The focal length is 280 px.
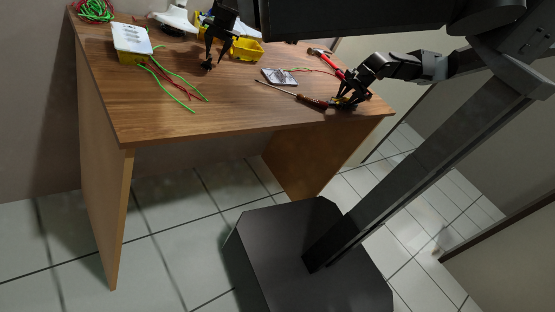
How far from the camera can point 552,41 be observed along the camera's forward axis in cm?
67.2

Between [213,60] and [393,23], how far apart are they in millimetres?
540

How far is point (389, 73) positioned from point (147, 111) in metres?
0.781

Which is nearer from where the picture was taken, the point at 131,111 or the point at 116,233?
the point at 131,111

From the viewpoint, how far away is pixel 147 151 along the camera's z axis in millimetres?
1315

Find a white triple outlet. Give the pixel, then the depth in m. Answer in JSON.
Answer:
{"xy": [134, 52], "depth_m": 0.650}

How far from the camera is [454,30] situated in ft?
1.808

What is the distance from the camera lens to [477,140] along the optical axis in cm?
74.0

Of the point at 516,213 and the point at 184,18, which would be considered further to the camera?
the point at 516,213

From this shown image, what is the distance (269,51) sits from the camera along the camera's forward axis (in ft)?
3.557

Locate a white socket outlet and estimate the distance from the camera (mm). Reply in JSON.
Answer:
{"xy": [278, 77], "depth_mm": 950}

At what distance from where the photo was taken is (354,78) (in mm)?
914

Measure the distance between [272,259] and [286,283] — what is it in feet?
0.334

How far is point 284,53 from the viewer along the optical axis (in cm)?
113.1

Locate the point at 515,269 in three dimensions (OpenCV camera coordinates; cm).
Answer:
(137.9, 65.9, 164.0)

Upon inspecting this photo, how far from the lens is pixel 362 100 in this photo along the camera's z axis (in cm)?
98.2

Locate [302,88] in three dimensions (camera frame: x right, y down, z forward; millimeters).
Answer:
(86, -238, 987)

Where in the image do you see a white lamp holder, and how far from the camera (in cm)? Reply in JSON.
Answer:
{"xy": [172, 19], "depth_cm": 81.9}

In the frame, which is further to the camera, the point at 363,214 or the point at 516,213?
the point at 516,213

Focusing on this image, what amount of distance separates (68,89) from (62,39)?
0.567 ft

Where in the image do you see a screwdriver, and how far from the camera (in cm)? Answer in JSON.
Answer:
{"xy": [322, 106], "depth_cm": 91.6}
